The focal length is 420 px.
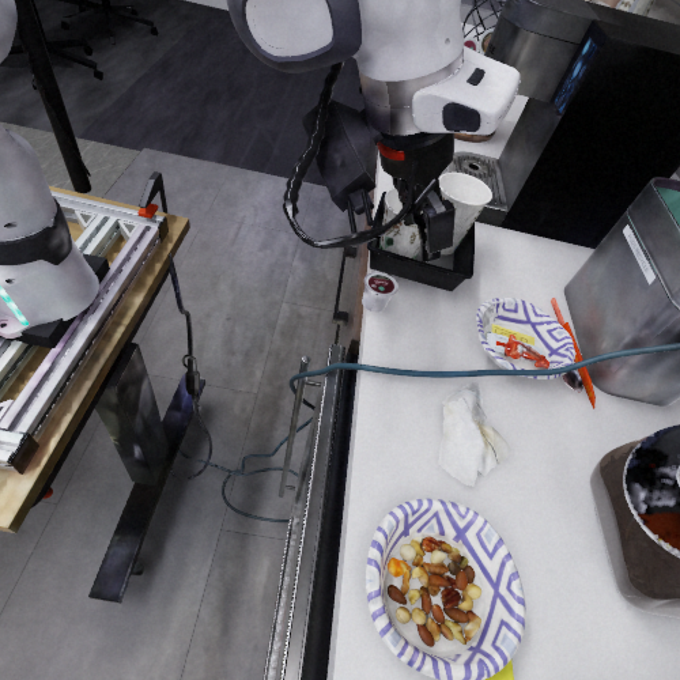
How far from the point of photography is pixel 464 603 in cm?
40.9

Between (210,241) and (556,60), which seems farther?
(210,241)

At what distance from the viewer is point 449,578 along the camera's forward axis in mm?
423

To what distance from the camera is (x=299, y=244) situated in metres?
2.027

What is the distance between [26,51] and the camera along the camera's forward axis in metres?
0.664

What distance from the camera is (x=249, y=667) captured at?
3.373 feet

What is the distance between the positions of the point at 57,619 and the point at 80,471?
37.1cm

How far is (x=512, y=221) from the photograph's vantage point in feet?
2.727

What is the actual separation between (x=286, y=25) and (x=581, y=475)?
571mm

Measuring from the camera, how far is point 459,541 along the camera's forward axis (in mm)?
446

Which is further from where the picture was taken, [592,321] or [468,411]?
[592,321]

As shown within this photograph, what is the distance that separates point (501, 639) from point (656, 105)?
76.0 cm

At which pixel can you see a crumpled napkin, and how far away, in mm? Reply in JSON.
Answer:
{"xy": [456, 446], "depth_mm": 512}

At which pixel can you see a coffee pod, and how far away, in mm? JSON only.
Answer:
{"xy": [374, 287], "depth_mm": 614}

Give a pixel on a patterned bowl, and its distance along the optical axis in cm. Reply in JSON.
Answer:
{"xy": [543, 323], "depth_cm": 65.6}

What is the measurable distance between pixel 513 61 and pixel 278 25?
1.834ft

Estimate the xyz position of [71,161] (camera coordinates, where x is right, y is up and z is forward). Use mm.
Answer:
(-513, 342, 814)

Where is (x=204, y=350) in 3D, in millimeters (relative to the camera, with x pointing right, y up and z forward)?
(-500, -38, 1569)

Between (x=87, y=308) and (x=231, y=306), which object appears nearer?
(x=87, y=308)

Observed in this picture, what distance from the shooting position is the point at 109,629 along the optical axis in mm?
1029
